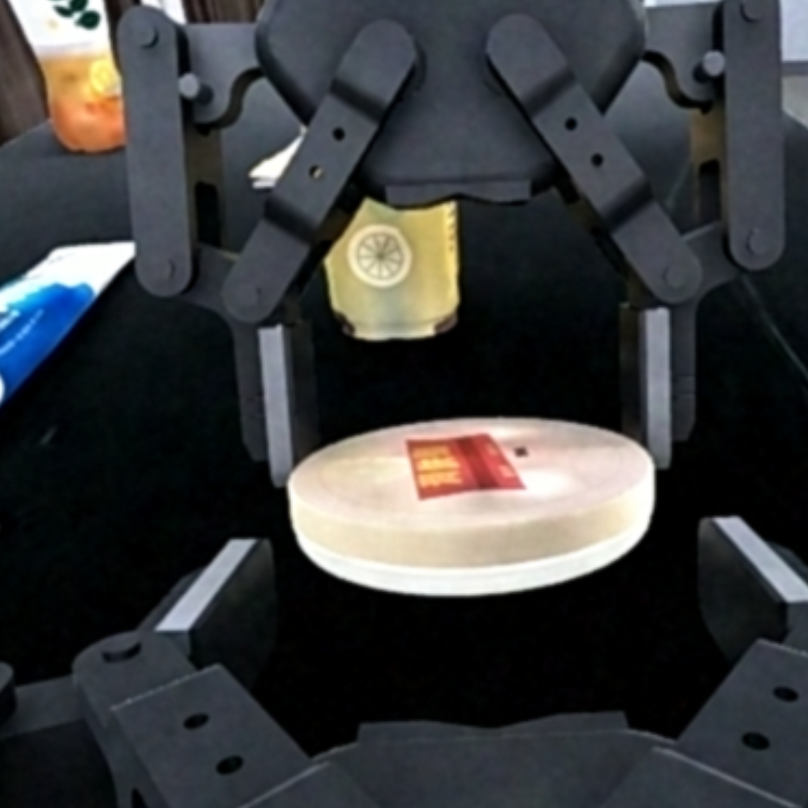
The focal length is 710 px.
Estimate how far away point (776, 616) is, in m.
0.106
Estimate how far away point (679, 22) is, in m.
0.155
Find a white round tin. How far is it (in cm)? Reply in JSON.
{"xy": [445, 585], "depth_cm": 12.3}
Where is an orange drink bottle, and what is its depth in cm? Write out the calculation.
Position in the image: (94, 120)
Endpoints: (28, 38), (103, 11)
Size in pixels = sqrt((103 - 28)**2 + (38 - 11)**2) = 80 px
True size ~ 6.2 cm
Depth = focal length * true size / size in pixels = 710 * 6.2 / 80 = 55.0 cm
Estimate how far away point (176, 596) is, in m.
0.125
